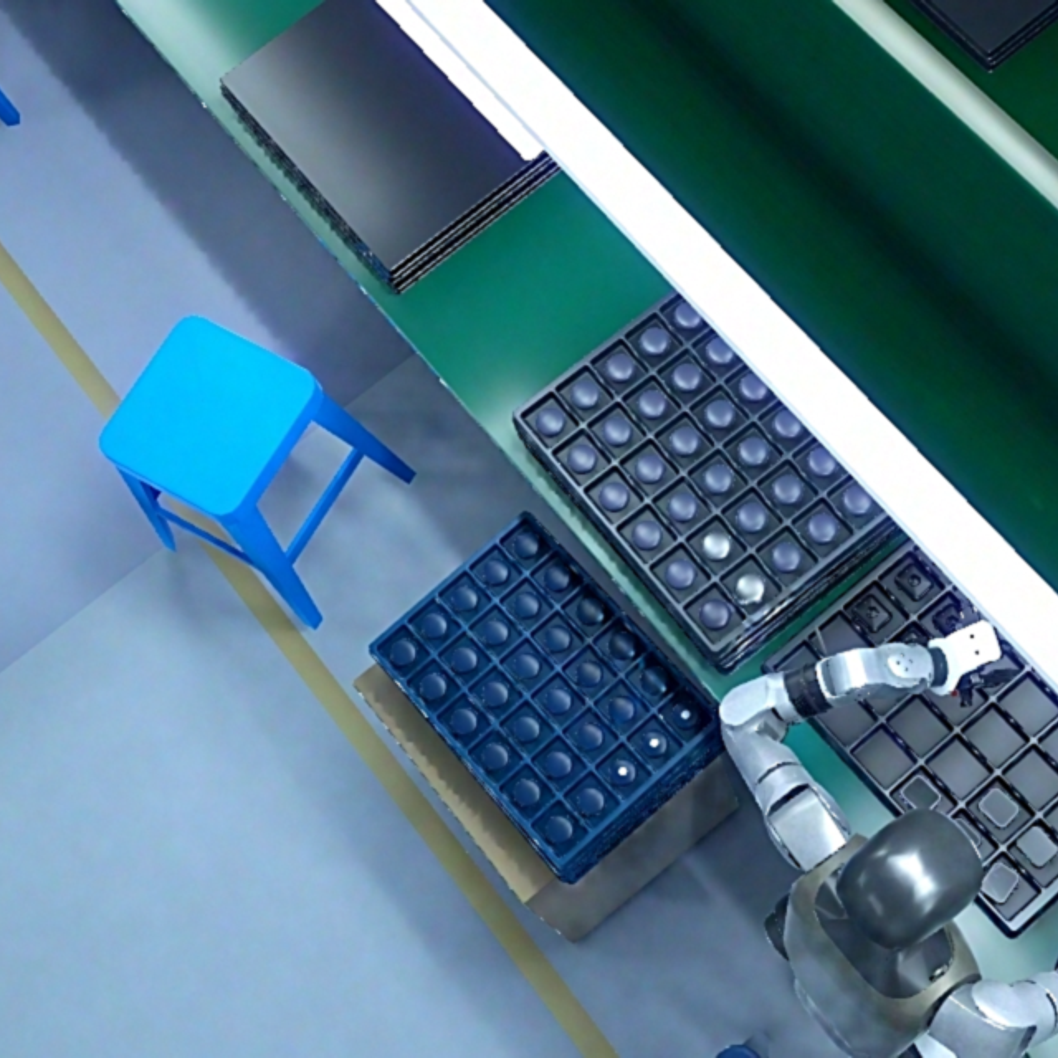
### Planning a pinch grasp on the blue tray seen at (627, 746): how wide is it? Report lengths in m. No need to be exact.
0.3 m

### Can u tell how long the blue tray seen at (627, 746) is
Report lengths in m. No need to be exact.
0.5 m

